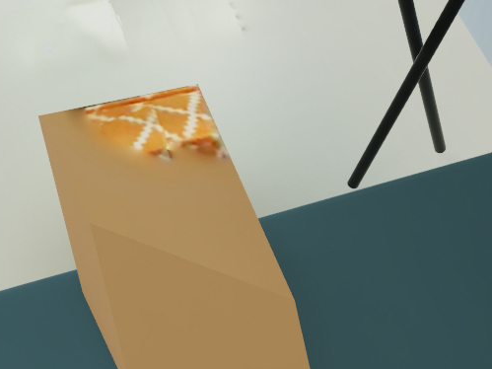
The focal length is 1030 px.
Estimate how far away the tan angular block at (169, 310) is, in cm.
108.4
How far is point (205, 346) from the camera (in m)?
1.028
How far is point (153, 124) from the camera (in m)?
1.091
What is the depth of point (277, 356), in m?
1.009
